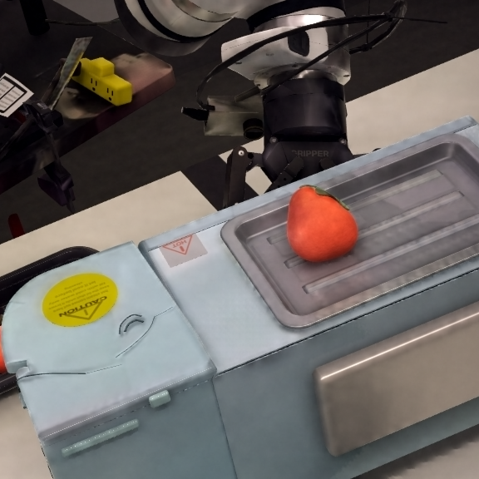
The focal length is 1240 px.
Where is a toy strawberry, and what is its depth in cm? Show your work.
Location: (333, 222)
Edges: (322, 188), (322, 260)
Apparent size = 260 - 188 = 72 px
Real size ~ 5.7 cm
Depth = focal length * real size / apparent size = 1240 * 5.7 / 72 = 98.2 cm
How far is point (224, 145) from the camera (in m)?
2.777
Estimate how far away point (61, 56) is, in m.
1.679
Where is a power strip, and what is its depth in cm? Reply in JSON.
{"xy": [91, 78], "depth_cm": 157.6}
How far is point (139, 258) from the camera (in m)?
1.013
